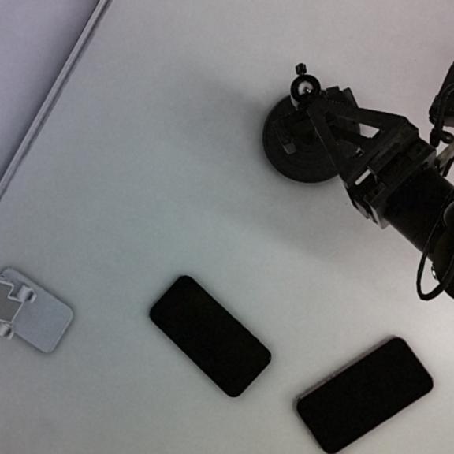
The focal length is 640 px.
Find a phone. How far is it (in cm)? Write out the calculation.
Location: (328, 409)
Edge pixels: (309, 430), (418, 359)
Size in pixels = √((418 - 309)² + (430 - 359)²) = 130 px
True size ≈ 14.6 cm
Distance from the camera = focal length · true size / size in pixels = 640 · 14.6 / 130 = 71.9 cm
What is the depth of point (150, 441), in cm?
77.6
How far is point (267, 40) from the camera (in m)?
0.793
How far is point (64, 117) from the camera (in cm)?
84.0
